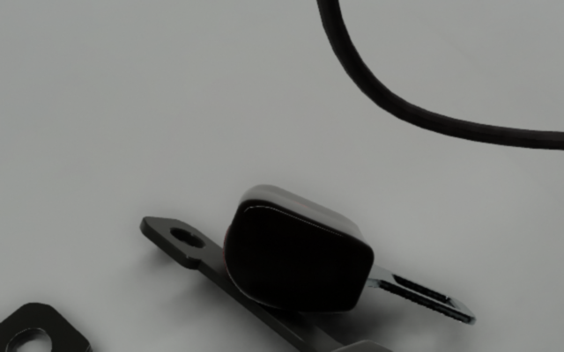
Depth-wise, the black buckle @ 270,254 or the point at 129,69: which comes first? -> Looks like the black buckle @ 270,254.
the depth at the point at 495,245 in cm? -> Somewhere near 23.2 cm.
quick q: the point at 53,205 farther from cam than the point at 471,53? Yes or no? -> No.
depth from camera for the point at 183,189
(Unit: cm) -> I'd estimate 23.3 cm.
